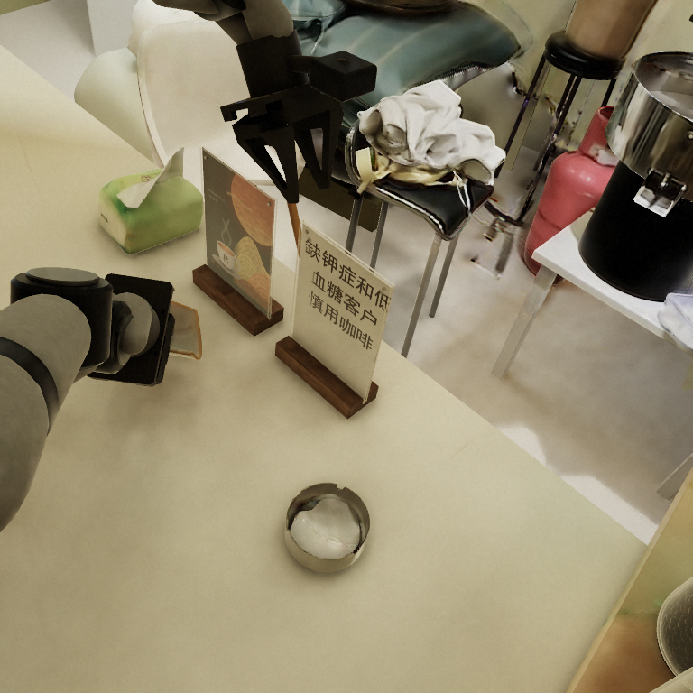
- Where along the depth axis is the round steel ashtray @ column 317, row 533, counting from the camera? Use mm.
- 625 millimetres
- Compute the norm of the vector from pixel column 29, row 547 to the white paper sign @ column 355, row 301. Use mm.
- 389 millimetres
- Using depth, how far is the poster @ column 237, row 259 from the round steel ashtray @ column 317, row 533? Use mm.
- 350 millimetres
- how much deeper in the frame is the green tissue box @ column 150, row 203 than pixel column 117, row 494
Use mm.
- 212 millimetres
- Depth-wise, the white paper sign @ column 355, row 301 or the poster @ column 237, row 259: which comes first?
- the white paper sign
